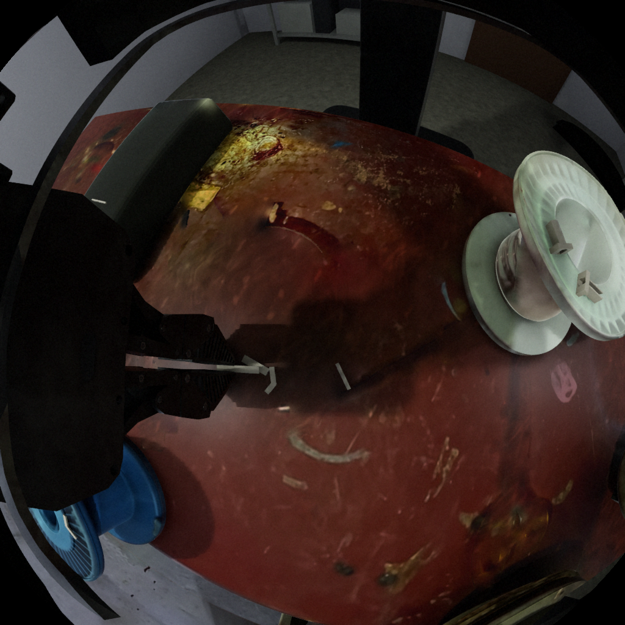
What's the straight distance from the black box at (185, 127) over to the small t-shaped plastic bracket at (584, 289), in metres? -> About 0.345 m.
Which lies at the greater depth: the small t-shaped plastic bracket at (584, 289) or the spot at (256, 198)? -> The spot at (256, 198).
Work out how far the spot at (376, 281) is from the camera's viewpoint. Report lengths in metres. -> About 0.209 m.
